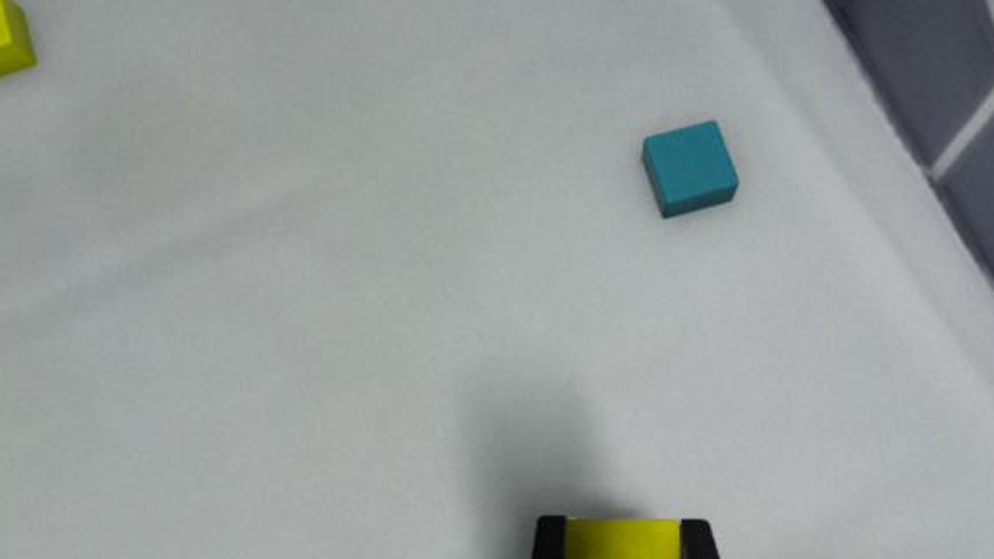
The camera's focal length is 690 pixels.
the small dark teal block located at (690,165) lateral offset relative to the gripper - right: 3.1 centimeters
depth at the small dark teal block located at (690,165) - 27.1 centimeters
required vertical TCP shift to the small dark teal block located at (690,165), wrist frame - up: 7.2 centimeters
